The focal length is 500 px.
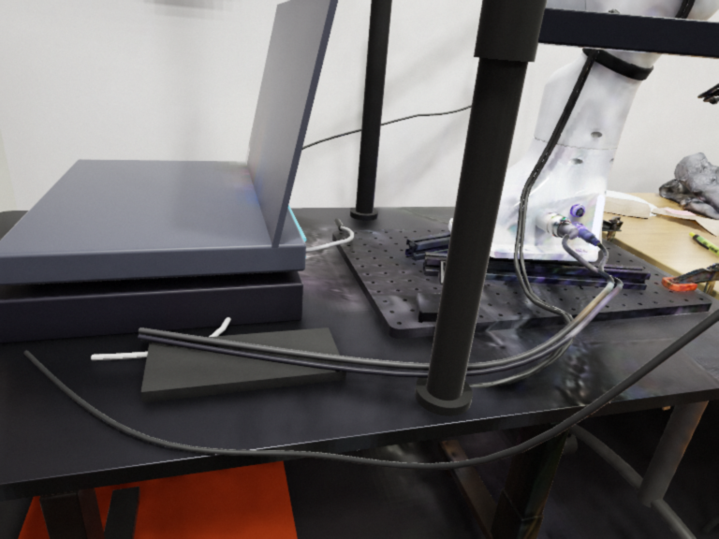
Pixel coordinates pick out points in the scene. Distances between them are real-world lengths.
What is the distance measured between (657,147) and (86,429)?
145.5 cm

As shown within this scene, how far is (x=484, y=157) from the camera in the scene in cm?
35.2

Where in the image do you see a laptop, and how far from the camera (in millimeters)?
[86, 209], 571 millimeters

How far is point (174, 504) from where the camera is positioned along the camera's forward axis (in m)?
1.230

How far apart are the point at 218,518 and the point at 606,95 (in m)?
1.198

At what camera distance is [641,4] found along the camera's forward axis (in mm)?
543

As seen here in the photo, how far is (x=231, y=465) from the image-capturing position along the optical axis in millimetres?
385

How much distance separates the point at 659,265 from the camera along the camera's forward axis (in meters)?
0.836

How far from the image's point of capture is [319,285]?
64.8cm

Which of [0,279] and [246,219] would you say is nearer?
[0,279]

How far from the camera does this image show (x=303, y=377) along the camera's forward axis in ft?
1.503

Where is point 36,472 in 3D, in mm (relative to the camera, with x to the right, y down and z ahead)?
(-227, 143, 351)

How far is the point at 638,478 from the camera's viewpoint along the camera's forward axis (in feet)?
3.997

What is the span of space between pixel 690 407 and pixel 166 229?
1.103m

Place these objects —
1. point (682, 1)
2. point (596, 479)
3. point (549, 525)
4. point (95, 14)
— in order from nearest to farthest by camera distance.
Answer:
point (682, 1) < point (95, 14) < point (549, 525) < point (596, 479)

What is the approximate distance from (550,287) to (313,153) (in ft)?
2.061

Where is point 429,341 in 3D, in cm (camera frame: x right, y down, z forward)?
(7.7, 7.9, 54.6)

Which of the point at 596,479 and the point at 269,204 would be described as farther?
the point at 596,479
